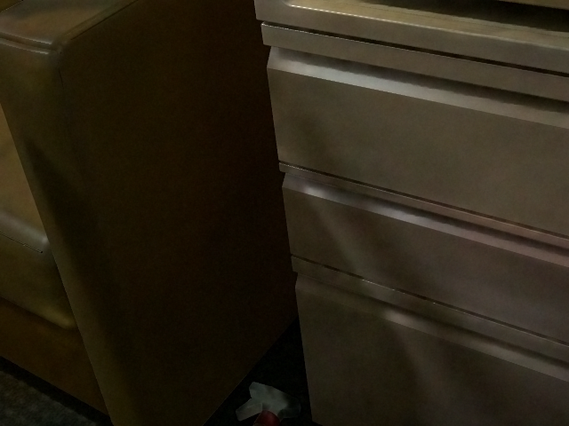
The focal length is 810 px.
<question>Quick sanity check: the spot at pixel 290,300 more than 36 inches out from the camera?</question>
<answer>Yes</answer>
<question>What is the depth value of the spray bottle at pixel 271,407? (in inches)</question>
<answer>46.4 inches</answer>
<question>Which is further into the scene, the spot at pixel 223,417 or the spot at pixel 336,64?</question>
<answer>The spot at pixel 223,417</answer>
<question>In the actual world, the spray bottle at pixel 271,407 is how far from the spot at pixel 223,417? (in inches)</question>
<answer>3.5 inches</answer>
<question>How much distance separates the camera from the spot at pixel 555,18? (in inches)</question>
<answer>25.2 inches</answer>
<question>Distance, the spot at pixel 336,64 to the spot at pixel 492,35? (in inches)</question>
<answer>6.1 inches</answer>
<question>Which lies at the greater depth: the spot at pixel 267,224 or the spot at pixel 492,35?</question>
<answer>The spot at pixel 267,224</answer>
